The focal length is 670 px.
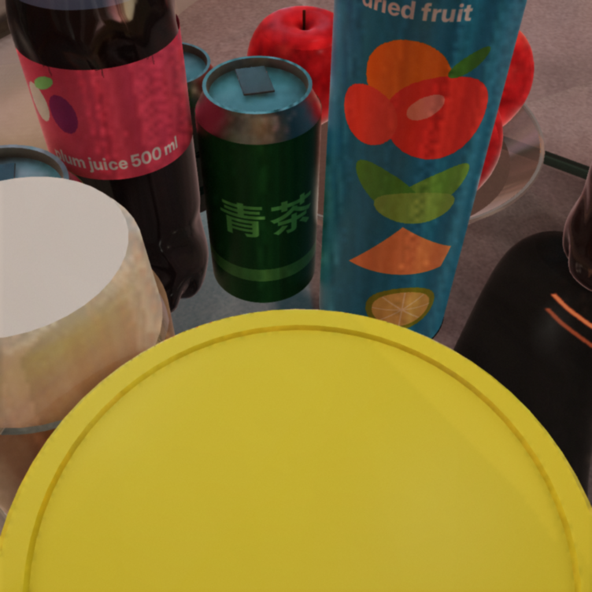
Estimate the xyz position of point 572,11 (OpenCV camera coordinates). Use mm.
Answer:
(609, -626, 1480)

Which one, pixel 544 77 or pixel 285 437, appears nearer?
pixel 285 437

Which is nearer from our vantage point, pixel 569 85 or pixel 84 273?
pixel 84 273

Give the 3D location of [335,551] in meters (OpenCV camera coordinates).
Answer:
(0.005, 0.030, 0.078)

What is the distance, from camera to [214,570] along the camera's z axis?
0.076m

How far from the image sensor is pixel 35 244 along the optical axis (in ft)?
0.373

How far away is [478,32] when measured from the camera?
0.718ft

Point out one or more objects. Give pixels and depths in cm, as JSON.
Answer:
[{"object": "dark green drink can", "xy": [281, 170], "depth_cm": 29.8}]

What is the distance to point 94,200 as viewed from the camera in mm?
122

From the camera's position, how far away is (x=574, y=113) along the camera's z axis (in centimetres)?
120.2

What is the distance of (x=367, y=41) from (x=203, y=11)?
137.8 centimetres

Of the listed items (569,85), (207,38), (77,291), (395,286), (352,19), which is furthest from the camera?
(207,38)

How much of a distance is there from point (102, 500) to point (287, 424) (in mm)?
25

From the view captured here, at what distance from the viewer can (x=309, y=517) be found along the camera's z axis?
0.080 m

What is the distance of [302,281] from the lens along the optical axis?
36.1cm

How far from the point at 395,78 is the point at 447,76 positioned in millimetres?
17

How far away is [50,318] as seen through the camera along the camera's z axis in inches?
4.05

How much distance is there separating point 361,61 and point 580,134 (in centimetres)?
105.2
